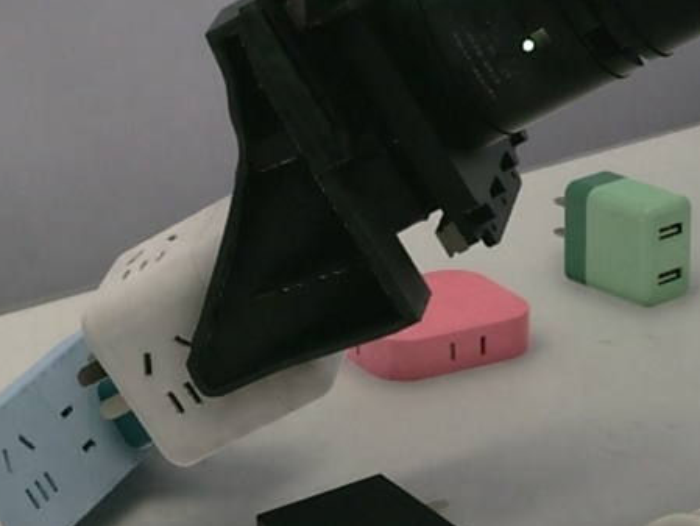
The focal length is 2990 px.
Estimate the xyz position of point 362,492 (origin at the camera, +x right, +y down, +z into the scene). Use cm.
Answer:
(0.4, 6.9, 90.0)

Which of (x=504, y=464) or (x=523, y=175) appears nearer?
(x=504, y=464)

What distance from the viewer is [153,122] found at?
1.20m

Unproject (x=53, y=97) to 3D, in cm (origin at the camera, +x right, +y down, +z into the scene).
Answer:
(-11.6, -6.5, 117.1)

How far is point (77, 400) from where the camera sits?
959 mm

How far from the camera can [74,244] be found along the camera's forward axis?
1.20 metres

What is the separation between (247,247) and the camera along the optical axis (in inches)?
33.39

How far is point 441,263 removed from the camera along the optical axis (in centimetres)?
118.0

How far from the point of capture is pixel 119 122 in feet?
3.92

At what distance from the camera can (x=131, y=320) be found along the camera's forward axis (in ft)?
2.87

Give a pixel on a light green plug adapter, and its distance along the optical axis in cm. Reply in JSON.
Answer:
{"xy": [619, 213], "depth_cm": 112.5}

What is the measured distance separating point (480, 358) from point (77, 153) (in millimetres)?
205

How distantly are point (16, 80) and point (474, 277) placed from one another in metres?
0.20

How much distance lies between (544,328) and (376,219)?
0.29 meters

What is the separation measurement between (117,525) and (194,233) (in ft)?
0.39

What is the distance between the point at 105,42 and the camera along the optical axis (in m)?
1.18

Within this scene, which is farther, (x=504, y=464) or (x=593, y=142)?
(x=593, y=142)

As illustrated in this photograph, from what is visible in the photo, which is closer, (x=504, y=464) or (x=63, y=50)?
(x=504, y=464)
